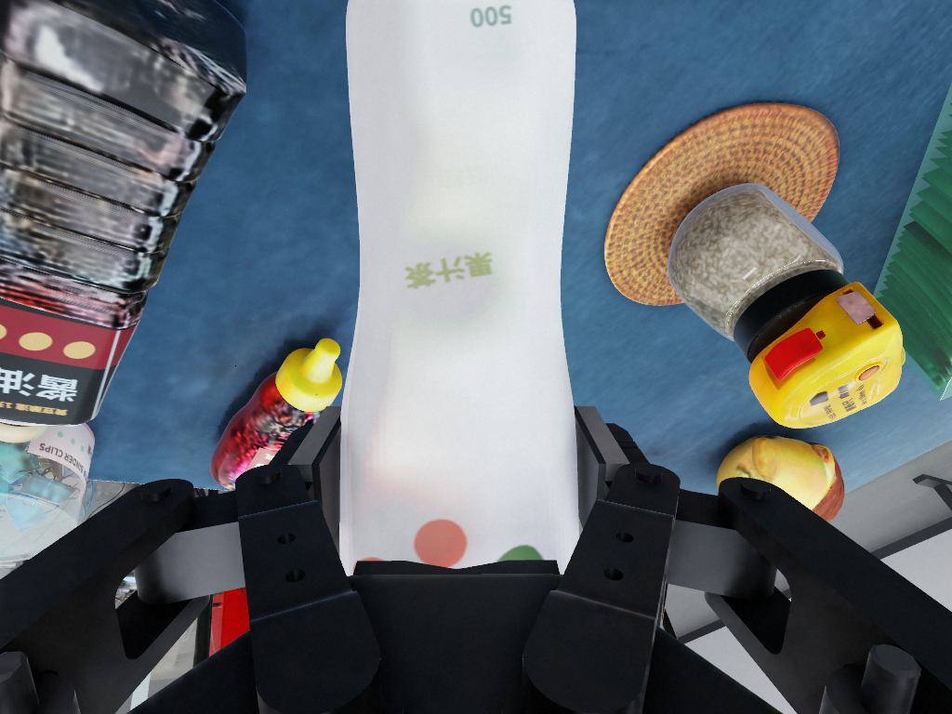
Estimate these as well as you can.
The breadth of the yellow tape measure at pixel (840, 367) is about 7 cm.
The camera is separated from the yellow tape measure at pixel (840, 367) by 27 cm.
